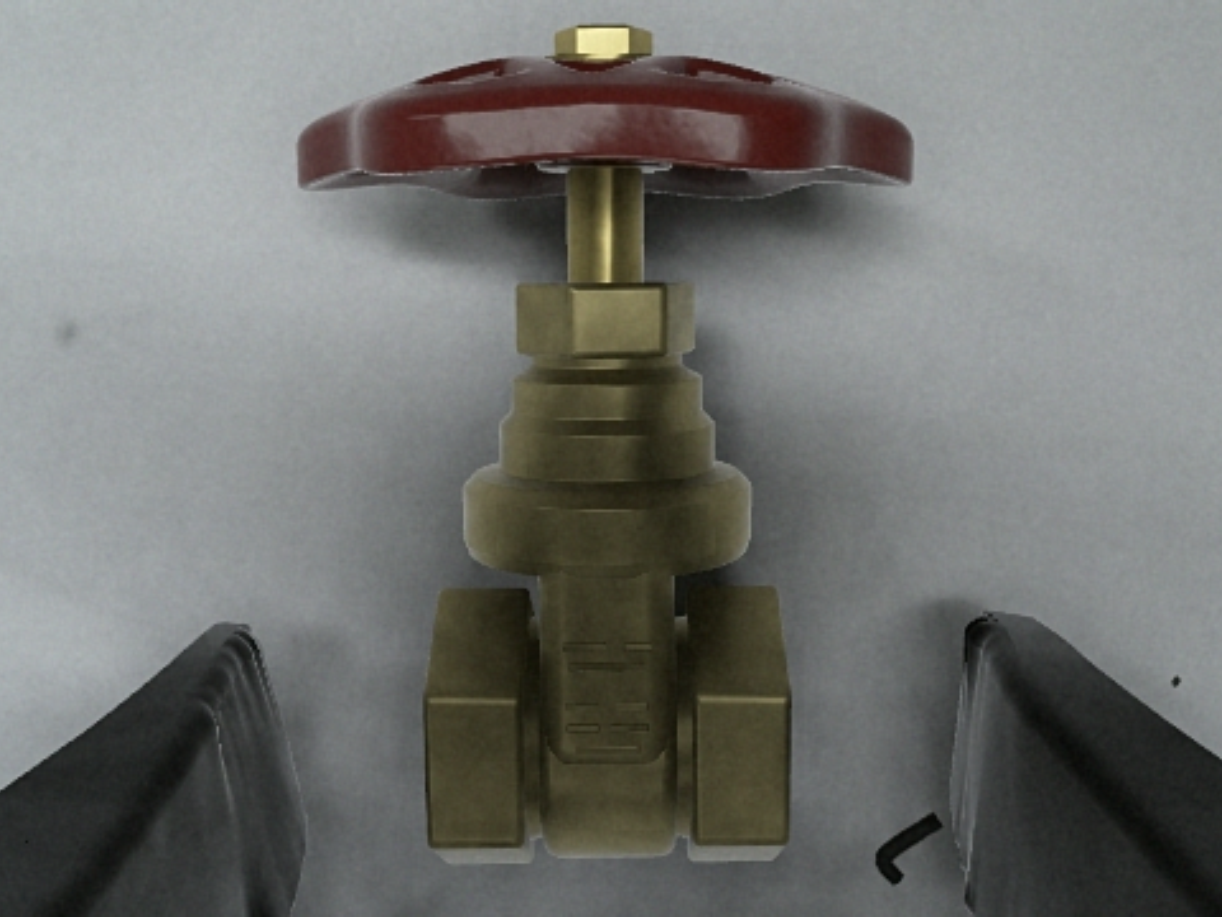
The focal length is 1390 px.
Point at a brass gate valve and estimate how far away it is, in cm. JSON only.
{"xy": [596, 408], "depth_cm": 11.6}
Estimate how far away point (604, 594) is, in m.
0.114
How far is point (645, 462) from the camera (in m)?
0.116
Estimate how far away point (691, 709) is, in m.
0.119
